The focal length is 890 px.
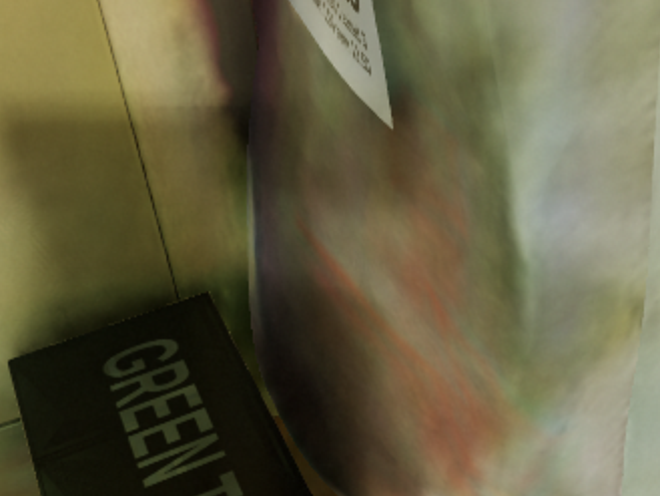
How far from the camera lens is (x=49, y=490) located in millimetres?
248

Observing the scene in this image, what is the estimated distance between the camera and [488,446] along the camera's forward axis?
206 millimetres

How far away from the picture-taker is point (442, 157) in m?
0.172

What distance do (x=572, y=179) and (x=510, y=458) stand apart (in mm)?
79

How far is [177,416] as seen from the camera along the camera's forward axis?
26.5cm

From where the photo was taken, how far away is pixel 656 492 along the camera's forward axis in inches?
8.61

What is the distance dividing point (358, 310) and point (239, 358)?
5.9cm

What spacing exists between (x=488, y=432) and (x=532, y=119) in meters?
0.085

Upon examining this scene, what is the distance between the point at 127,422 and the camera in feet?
0.868

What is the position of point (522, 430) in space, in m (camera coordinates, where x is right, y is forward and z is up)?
(0.044, 0.198, -0.041)

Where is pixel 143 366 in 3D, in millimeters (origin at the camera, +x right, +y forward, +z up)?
(-59, 281, -37)

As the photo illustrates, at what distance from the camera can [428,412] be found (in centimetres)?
22.4

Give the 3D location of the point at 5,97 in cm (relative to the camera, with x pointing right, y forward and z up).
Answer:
(-9.1, 25.4, 4.2)

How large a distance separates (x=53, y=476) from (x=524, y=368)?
0.143 m

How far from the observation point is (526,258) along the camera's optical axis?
16.0cm

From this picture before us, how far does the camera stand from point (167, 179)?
28.4 cm

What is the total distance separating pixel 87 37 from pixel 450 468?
0.154 metres
